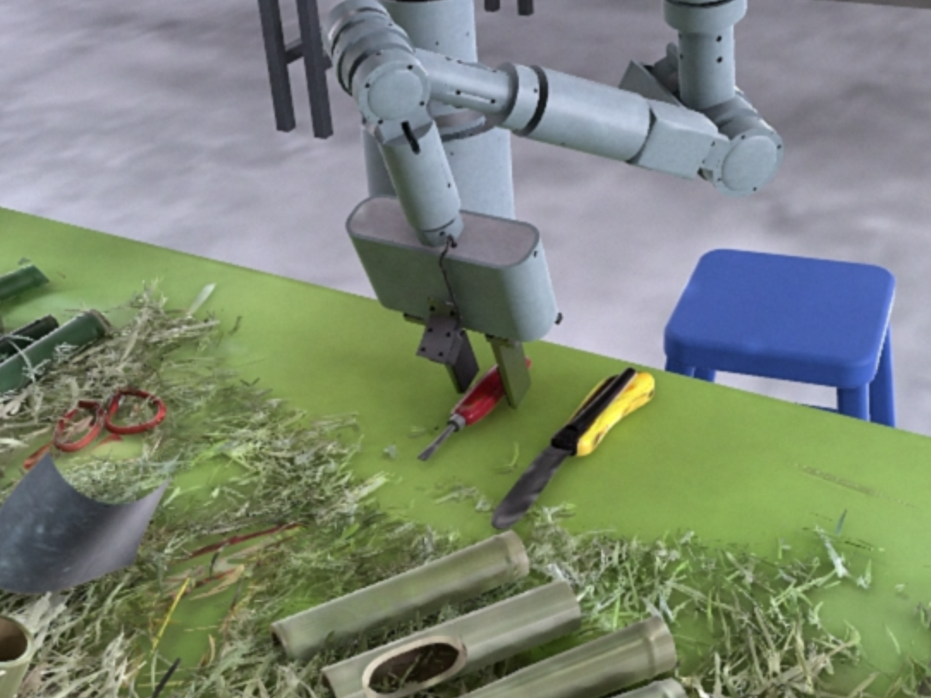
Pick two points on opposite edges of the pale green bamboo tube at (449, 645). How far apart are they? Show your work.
True span ≈ 3.5 cm
Edge pixels: (441, 622), (461, 675)
Span in the image = √((461 − 441)² + (675 − 622)²) = 57 px
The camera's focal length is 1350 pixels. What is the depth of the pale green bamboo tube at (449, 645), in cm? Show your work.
Distance from the camera = focal length × true span ÷ span in the image = 1350 × 3.5 ÷ 57 = 82.9 cm
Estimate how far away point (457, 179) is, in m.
1.427
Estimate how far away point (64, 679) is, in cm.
87.7
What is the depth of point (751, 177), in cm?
111.3
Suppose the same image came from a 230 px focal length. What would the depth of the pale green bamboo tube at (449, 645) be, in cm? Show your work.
Distance from the camera = focal length × true span ÷ span in the image = 230 × 3.5 ÷ 57 = 14.1 cm
